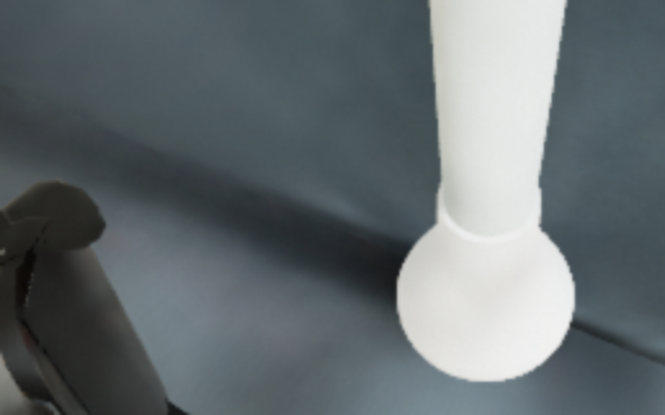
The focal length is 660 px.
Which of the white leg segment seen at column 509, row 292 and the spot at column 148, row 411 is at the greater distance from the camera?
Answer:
The white leg segment seen at column 509, row 292.
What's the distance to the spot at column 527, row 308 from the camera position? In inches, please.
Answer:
8.2 in.
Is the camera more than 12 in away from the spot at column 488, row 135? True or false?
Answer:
False.
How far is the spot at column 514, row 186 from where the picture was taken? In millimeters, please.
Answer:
161 mm.
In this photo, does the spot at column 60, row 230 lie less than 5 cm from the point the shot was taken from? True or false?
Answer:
False.
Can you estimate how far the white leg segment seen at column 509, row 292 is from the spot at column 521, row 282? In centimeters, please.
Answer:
0.5 cm.
